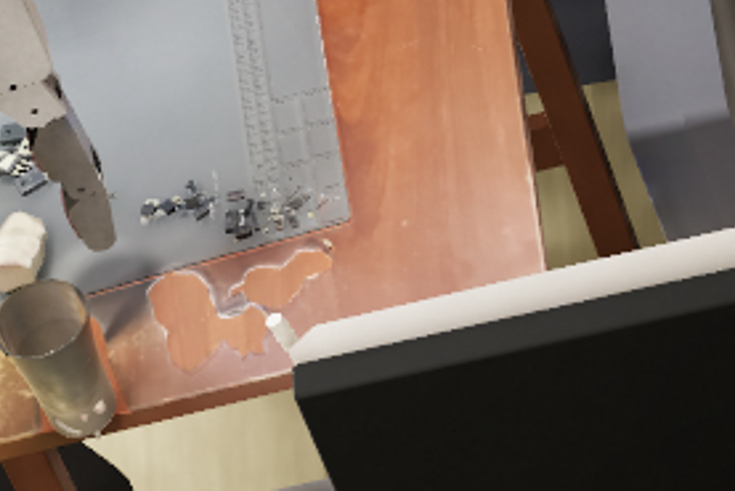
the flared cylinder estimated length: 0.11m
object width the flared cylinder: 0.06m
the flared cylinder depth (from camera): 4.00m
